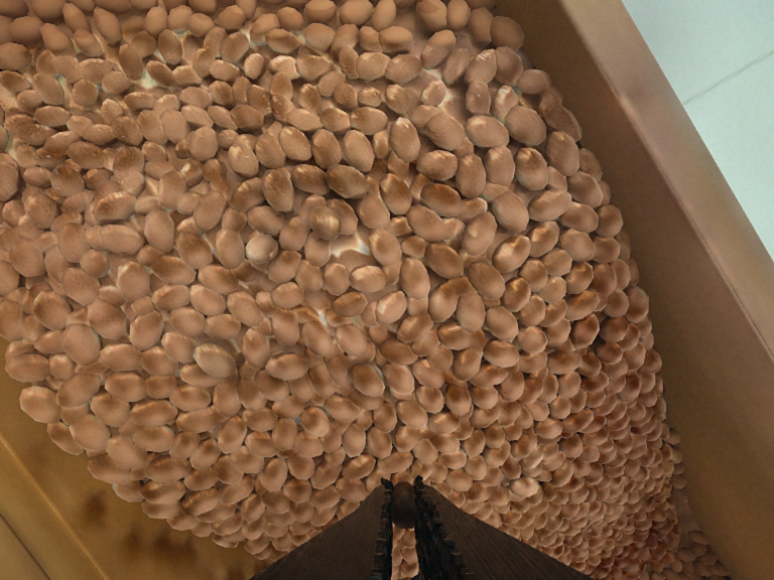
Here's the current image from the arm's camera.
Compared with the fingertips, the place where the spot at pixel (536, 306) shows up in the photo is higher.
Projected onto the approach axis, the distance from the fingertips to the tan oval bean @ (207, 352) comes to 1 inch.
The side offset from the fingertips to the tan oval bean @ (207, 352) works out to 3 inches left.
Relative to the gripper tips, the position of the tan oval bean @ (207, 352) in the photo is higher.
